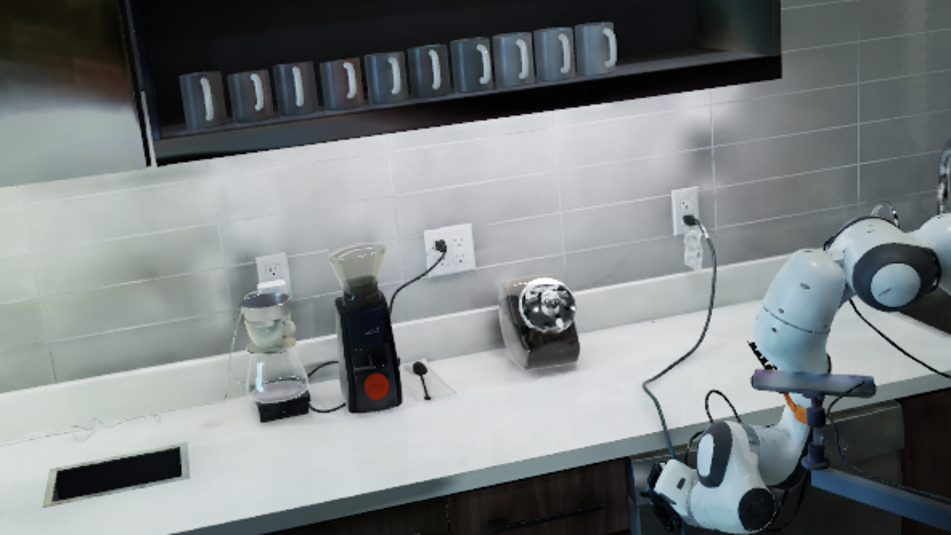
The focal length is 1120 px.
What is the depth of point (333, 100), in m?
2.23
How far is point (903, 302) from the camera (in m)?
1.64
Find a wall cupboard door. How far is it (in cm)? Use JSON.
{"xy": [40, 66], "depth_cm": 201.7}
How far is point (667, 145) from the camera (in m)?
2.72
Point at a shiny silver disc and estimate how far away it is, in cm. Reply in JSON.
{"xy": [540, 314], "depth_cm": 248.8}
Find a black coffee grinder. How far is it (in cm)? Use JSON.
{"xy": [370, 354], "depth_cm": 239.3}
